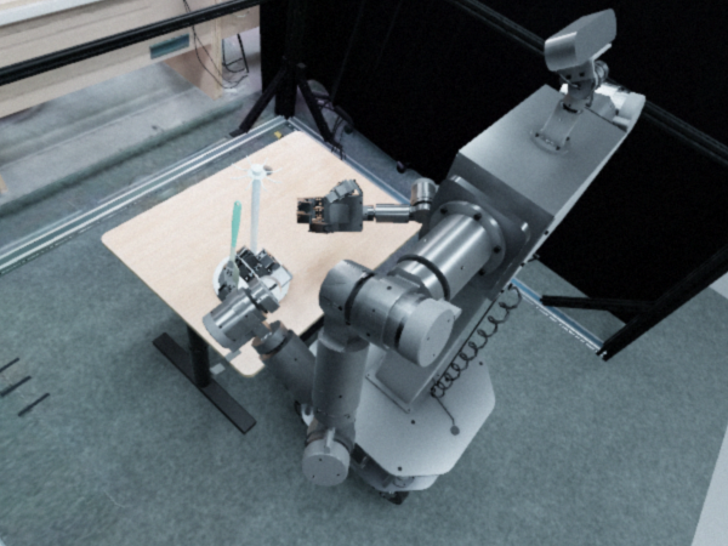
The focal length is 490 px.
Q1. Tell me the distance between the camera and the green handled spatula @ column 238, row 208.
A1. 3.2 feet

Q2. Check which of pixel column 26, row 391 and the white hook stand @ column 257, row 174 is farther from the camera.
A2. pixel column 26, row 391

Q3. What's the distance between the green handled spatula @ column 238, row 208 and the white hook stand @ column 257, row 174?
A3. 0.4 feet

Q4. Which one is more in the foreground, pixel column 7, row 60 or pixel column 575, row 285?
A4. pixel column 7, row 60

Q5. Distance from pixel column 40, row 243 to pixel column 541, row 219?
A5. 6.5 feet

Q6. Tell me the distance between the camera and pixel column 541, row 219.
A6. 2.3 feet

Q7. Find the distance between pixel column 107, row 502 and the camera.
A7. 5.0 feet

